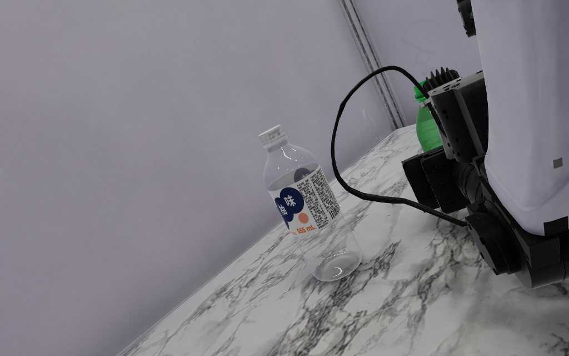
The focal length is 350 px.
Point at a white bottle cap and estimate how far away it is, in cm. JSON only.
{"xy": [270, 136], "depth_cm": 39.4}
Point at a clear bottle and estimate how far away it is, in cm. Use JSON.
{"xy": [287, 182], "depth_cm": 38.6}
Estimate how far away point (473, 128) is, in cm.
24.1
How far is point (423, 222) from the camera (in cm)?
44.8
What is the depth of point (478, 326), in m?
0.266
